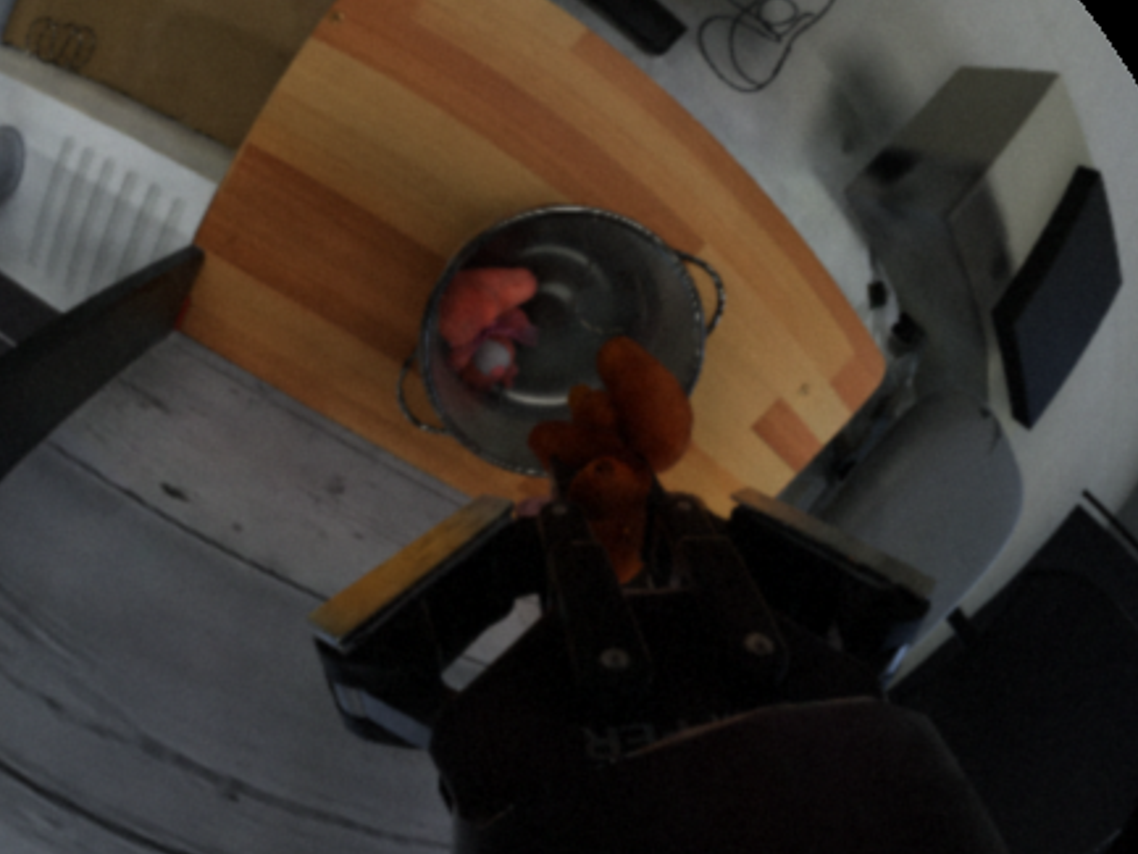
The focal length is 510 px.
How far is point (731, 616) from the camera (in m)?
0.082
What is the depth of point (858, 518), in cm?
46.4
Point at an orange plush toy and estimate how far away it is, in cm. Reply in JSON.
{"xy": [597, 437], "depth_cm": 15.8}
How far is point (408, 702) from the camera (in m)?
0.083
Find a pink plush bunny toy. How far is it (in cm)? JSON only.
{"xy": [492, 295], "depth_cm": 21.6}
